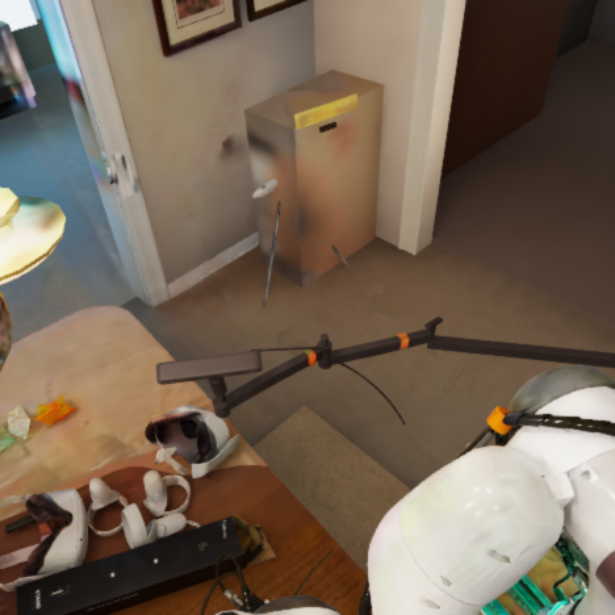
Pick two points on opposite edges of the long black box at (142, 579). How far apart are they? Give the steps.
Physical size ≈ 10.3 cm
Opposite edges: (132, 549), (149, 600)
Size in pixels = sqrt((149 - 132)^2 + (600 - 549)^2) = 54 px
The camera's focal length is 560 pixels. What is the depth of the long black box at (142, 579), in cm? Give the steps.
Distance from the camera = focal length * physical size / size in pixels = 560 * 10.3 / 54 = 106.8 cm
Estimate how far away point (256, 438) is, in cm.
233.3
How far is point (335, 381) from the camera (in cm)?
251.3
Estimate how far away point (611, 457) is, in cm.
44.5
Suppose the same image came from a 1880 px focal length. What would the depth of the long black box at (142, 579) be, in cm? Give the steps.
Distance from the camera = focal length * physical size / size in pixels = 1880 * 10.3 / 54 = 358.6 cm
